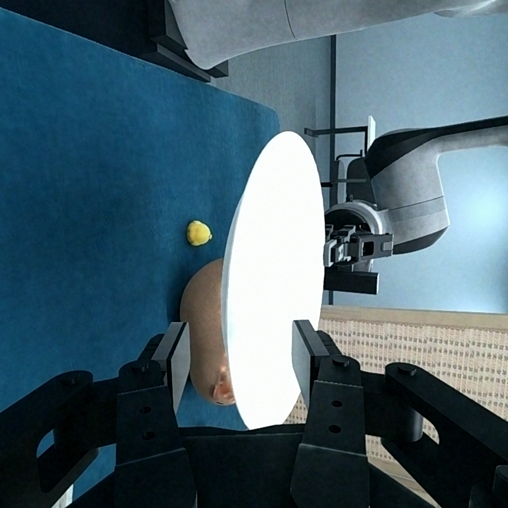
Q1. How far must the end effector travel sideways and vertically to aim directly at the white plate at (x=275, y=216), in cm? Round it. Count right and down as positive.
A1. [3, -5]

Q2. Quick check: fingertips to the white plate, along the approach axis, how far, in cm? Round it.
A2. 11

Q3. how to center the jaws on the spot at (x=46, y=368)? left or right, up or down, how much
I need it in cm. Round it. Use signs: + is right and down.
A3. [-17, 9]

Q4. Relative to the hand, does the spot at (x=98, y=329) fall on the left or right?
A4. left

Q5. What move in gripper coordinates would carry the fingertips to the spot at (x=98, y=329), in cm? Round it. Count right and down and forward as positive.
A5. [-15, 8, 22]

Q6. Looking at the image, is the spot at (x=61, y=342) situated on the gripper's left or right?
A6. left

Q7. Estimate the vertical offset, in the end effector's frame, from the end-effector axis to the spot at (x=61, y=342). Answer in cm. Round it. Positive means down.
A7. 8

